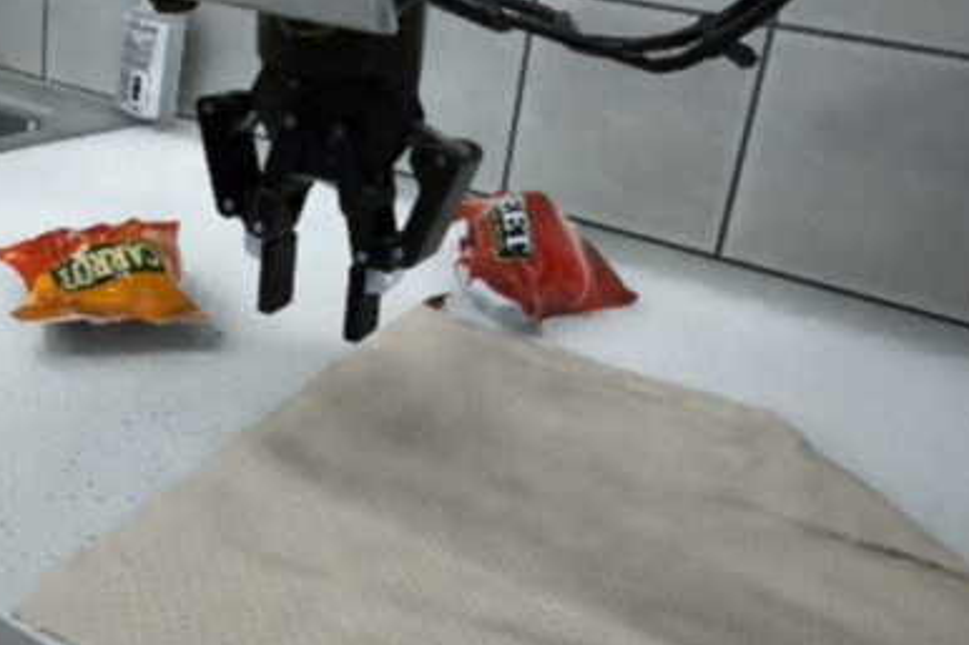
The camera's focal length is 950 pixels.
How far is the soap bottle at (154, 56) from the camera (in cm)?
105.0
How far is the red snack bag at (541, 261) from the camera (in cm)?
65.6
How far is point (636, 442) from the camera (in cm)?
49.8
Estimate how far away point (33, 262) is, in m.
0.555
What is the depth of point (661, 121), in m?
0.817
